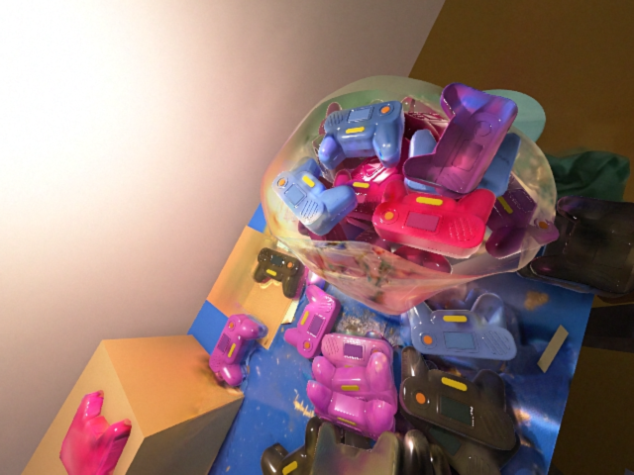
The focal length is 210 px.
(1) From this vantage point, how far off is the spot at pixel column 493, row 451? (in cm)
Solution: About 22.8 cm from the camera.
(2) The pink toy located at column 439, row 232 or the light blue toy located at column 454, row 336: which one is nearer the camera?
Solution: It's the pink toy.
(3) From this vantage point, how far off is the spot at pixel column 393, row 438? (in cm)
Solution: About 23.9 cm.
